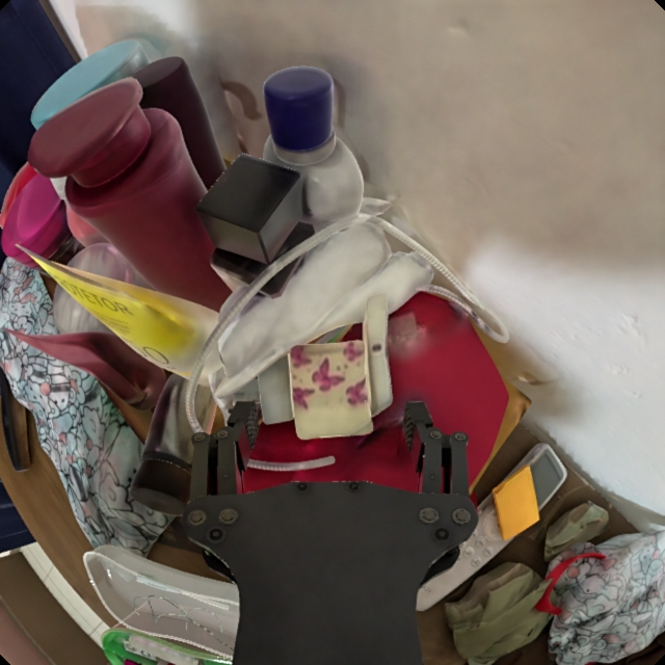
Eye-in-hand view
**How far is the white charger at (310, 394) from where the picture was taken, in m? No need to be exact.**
0.15 m

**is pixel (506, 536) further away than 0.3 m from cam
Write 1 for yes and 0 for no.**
0

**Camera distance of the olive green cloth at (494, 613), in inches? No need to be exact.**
6 in

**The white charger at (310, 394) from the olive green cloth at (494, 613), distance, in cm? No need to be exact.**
24 cm

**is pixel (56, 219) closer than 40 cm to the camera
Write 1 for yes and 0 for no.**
1

